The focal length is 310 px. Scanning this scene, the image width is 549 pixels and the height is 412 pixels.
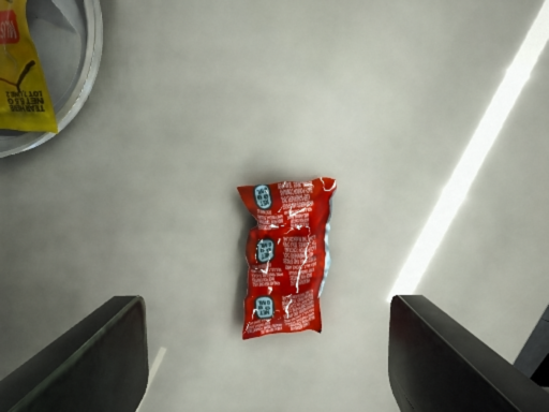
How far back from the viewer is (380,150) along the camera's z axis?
0.413 ft

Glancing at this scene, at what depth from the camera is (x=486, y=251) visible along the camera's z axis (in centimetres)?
13.2

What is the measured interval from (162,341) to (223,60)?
0.393 ft

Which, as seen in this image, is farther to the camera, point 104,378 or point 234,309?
point 234,309

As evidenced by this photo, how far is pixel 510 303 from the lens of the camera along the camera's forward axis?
0.135 m

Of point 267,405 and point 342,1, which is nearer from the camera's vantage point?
point 342,1

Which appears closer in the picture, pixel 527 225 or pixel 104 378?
pixel 104 378

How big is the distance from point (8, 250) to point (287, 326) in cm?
12.1

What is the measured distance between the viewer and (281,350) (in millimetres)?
137

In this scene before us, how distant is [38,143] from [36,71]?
2.5 cm

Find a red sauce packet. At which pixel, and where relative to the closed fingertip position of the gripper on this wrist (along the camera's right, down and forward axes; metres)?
(287, 285), offset (0.006, 0.002, 0.050)

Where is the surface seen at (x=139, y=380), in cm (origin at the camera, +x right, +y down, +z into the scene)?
(-2.8, 3.6, 6.5)

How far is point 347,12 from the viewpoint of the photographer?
11.9 cm

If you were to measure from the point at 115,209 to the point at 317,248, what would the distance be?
0.084 m

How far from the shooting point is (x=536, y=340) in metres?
1.059

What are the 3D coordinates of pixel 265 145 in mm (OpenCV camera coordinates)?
(-4, -24, 125)

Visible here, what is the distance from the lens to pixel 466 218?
130 millimetres

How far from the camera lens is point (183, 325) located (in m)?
0.136
